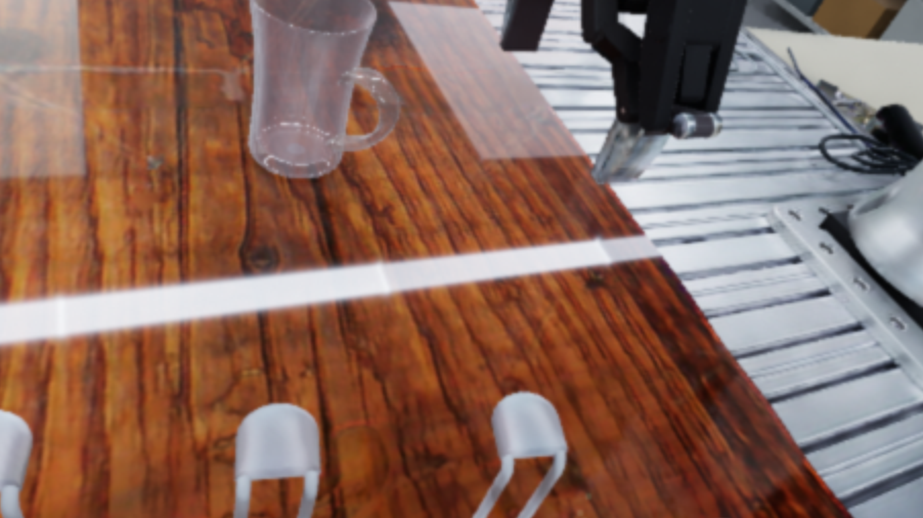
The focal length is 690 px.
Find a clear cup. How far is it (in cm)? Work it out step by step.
Position in the image: (291, 37)
Opposite edges: (253, 75), (378, 73)
Span in pixels = √((378 − 253)² + (75 − 73)²) = 125 px
Actual span ≈ 8.7 cm
Depth = focal length × actual span / span in pixels = 690 × 8.7 / 125 = 48.0 cm
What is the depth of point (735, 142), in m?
0.781
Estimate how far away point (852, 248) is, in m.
0.643
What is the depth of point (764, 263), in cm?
63.1
